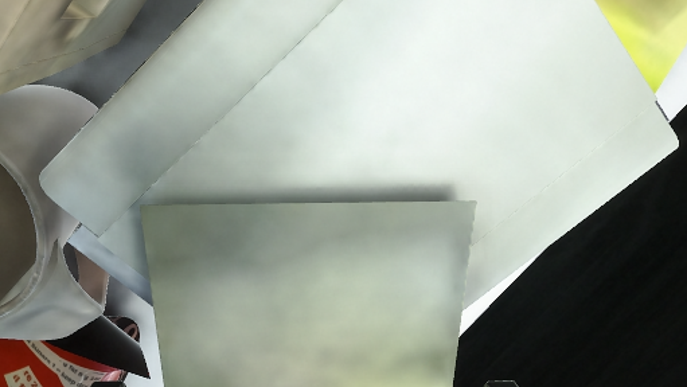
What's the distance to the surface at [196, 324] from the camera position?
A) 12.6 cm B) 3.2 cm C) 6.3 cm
A) 12.6 cm
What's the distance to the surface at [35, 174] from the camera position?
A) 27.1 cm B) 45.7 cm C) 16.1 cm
C) 16.1 cm
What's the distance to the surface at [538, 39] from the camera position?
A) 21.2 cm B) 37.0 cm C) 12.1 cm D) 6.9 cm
C) 12.1 cm
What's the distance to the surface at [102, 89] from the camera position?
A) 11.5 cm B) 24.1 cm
B) 24.1 cm
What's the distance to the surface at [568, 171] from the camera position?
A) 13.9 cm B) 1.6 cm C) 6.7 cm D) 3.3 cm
A) 13.9 cm
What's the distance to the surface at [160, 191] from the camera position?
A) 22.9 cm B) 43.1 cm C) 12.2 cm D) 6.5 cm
C) 12.2 cm
